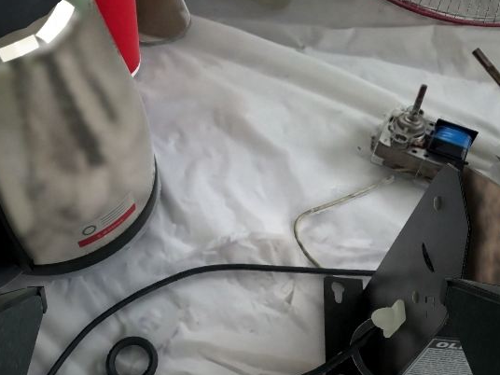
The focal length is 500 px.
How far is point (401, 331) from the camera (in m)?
0.295
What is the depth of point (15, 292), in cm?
9.7
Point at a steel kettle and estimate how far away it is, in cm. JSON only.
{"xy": [18, 77], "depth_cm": 28.2}
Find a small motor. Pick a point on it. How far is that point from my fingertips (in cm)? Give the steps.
Where the fingertips would meet: at (243, 292), depth ≈ 10.4 cm
Small motor: at (400, 134), depth ≈ 45.6 cm
Forward = object depth - fingertip depth = 45.6 - 10.4 = 35.2 cm
Right of the fingertips ≈ 16.3 cm
Down from the fingertips ≈ -6.7 cm
Total distance = √(forward² + right² + down²) = √(35.2² + 16.3² + (-6.7)²) = 39.4 cm
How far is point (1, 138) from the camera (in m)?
0.302
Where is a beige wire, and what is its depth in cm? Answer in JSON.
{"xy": [316, 208], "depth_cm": 44.7}
